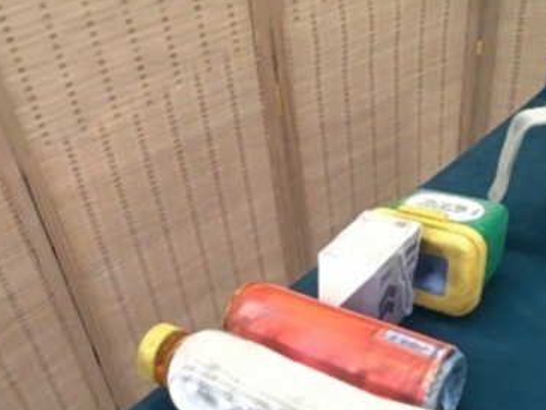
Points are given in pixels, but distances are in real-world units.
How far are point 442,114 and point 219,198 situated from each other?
58.6cm

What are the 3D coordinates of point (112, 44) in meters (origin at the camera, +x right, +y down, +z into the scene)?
(-0.256, -0.252, 0.902)

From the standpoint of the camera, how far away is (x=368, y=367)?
1.112 ft

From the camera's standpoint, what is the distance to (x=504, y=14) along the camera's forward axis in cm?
133.0

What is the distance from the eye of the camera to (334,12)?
1146 mm

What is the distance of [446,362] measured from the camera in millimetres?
330

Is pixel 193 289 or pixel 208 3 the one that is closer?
pixel 208 3

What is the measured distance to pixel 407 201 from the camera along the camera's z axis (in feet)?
1.544

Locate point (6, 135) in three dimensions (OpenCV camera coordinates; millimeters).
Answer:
(-404, -107, 826)

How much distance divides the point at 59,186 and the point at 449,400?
2.406 feet

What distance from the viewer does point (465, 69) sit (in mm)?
1385

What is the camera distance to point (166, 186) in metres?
1.038

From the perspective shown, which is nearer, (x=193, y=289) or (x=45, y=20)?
(x=45, y=20)

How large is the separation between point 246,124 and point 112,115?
10.67 inches

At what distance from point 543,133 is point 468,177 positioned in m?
0.118

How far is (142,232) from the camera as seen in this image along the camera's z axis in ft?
3.394
